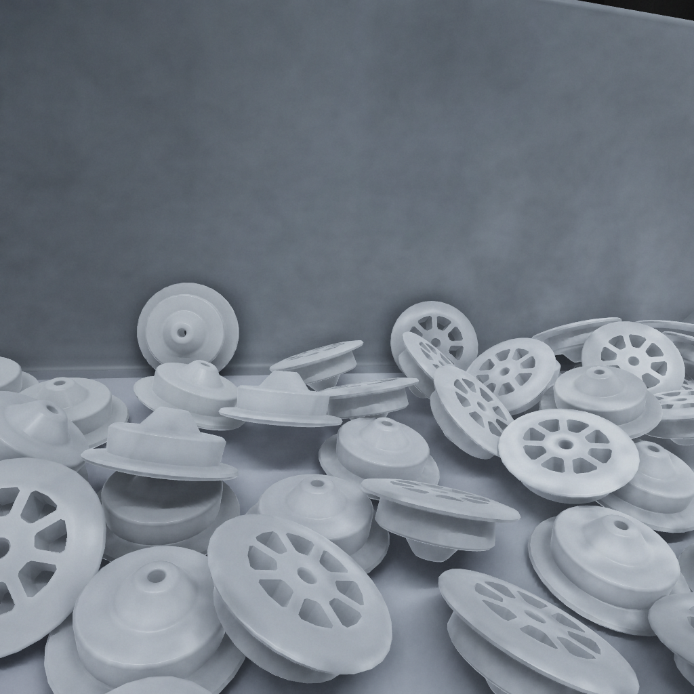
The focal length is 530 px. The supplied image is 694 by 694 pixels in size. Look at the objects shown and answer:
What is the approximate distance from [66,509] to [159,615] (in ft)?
0.075

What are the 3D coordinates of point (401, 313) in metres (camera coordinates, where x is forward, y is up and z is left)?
(0.171, 0.011, -0.018)

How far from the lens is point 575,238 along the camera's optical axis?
0.177 m

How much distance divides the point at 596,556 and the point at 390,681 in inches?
1.69

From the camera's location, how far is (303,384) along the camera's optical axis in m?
0.121

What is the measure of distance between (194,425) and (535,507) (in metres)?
0.076

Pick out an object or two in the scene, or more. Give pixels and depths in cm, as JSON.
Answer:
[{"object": "single heaped wheel", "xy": [499, 618], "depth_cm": 6.9}]

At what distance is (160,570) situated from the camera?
0.246 ft

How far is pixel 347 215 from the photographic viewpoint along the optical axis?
155 millimetres

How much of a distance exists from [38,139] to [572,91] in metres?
0.149

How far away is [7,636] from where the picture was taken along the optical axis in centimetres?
7.1

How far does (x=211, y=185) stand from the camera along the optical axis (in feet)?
0.470

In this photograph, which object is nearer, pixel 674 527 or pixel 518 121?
pixel 674 527

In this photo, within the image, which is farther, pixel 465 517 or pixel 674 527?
pixel 674 527

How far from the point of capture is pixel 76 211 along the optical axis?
0.138 metres

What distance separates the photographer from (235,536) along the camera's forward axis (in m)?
0.073

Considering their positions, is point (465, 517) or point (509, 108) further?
point (509, 108)

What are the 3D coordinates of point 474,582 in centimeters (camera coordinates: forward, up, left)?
(8.0, -3.6, -1.9)
